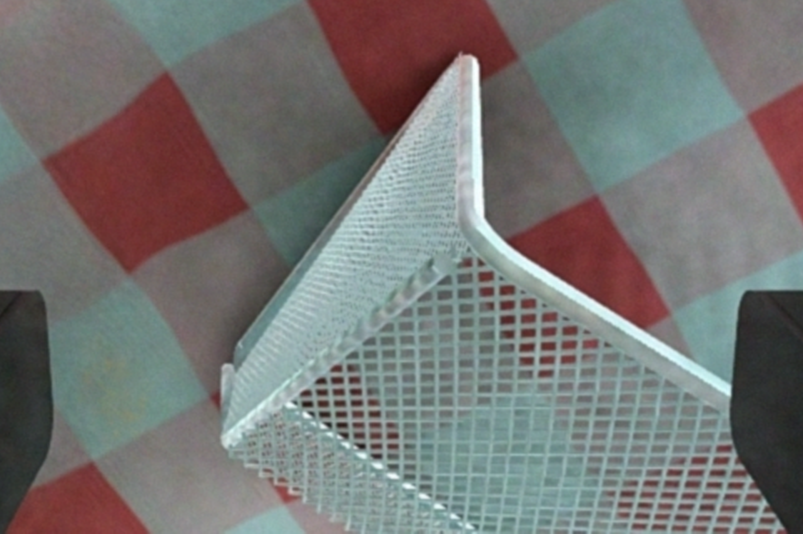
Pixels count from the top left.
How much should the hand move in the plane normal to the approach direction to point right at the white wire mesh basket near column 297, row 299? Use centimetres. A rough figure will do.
Left: 2 centimetres; down: 5 centimetres.
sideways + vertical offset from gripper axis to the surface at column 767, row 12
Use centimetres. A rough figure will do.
Right: 10 centimetres; up: 3 centimetres.
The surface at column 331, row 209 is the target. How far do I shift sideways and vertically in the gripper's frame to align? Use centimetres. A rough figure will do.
Left: 1 centimetre; down: 3 centimetres.
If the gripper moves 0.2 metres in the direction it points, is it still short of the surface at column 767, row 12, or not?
No.
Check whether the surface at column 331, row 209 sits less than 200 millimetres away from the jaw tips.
Yes.
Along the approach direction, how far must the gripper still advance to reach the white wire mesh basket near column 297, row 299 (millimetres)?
130 millimetres.
